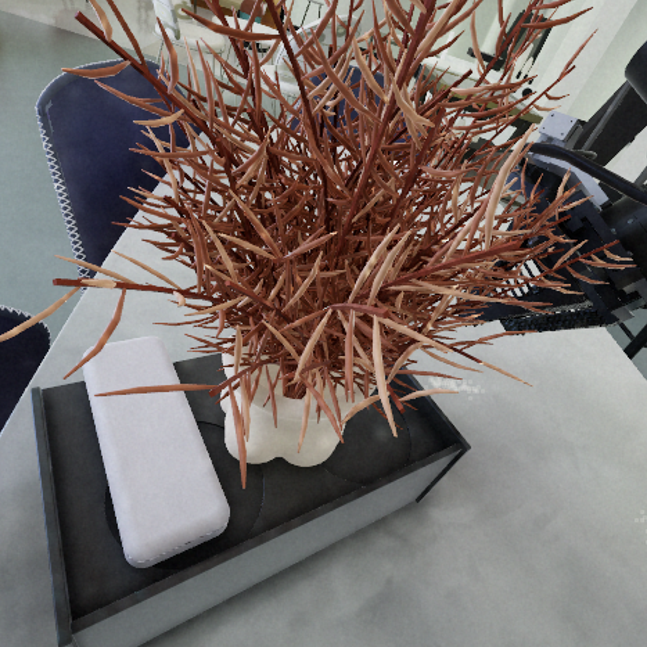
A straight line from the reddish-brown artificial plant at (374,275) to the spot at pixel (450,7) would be 7 cm long.
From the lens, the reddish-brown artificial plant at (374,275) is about 14 cm away.
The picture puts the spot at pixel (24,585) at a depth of 23 cm.
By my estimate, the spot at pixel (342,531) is 28 cm from the camera.
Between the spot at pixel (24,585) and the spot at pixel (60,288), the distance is 133 cm.
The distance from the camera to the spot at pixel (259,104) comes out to 12 cm.
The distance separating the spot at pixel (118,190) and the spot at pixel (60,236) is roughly 105 cm.
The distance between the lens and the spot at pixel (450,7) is 10 cm.
